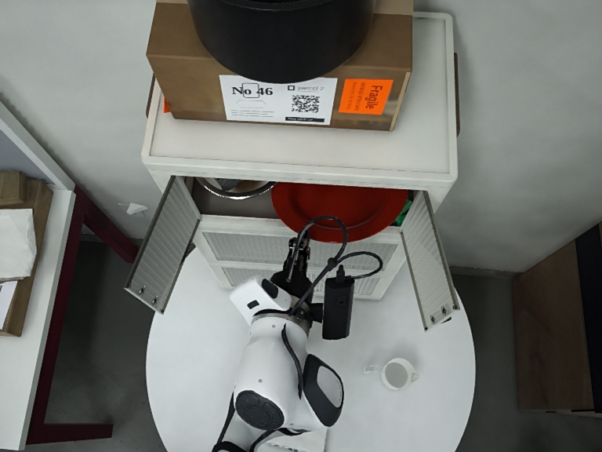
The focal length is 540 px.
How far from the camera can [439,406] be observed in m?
1.449

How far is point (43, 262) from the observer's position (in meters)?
1.581

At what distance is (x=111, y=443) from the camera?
6.936 feet

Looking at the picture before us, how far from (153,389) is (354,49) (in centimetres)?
115.1

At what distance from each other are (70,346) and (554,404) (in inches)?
73.88

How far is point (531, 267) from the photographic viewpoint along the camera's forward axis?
2.127m

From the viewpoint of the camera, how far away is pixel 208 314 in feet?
5.045

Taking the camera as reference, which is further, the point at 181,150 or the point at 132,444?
the point at 132,444

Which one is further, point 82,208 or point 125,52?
point 82,208

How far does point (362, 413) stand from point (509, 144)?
0.790 m

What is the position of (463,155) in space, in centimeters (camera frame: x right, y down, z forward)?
(41.2, -17.8, 136.3)

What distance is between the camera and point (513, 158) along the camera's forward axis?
135.5 cm

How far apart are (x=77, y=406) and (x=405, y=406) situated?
140.1cm

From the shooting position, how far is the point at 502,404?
215.5 centimetres

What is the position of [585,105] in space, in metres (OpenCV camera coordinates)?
(0.590, -0.250, 1.117)

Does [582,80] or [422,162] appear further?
[582,80]

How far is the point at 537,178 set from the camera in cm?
144.2
